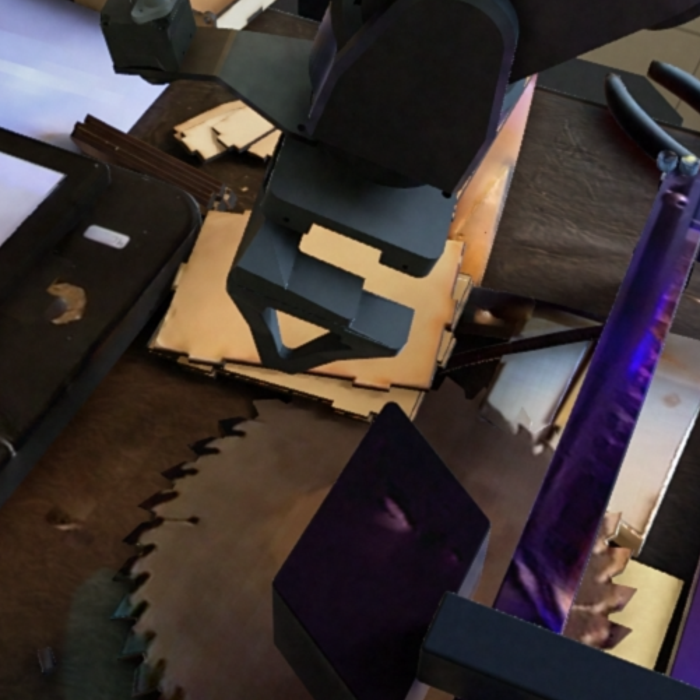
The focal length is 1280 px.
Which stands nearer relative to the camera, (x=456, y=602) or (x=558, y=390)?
(x=456, y=602)

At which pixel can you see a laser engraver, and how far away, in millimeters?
[383, 646], 363 millimeters

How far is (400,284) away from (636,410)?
144 mm

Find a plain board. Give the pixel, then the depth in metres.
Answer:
[329,391], 0.531 metres

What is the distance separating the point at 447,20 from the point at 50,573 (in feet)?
0.840

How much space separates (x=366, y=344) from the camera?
0.454 meters

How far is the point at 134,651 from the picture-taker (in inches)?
18.14

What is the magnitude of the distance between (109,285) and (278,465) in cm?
11.5

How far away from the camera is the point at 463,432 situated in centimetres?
52.0

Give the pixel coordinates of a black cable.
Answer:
(470, 355)

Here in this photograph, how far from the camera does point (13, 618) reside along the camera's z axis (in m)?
0.473

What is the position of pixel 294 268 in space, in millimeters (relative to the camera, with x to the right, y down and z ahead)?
(-20, -28, 449)

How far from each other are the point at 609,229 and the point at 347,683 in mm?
331

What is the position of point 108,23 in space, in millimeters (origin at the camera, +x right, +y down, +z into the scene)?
(-83, -113, 443)

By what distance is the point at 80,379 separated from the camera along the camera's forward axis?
529 mm

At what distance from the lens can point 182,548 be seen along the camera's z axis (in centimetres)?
49.1

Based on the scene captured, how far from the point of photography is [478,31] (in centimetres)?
37.3

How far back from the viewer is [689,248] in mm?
503

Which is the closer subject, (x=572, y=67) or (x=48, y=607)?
(x=48, y=607)

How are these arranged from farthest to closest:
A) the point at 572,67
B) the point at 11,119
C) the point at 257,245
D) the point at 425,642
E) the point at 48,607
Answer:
1. the point at 572,67
2. the point at 11,119
3. the point at 48,607
4. the point at 257,245
5. the point at 425,642
